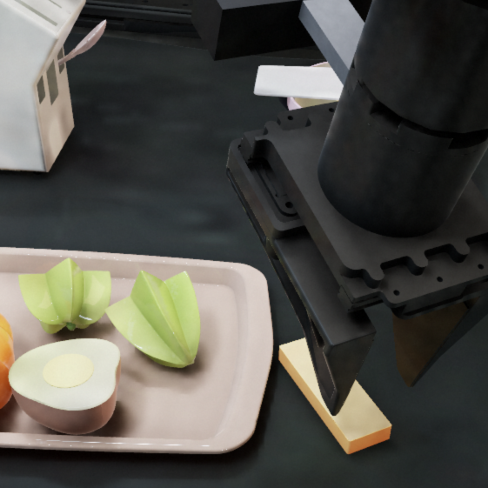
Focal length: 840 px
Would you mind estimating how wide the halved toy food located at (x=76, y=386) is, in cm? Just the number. 4.8
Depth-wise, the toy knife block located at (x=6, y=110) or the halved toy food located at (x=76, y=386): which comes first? halved toy food
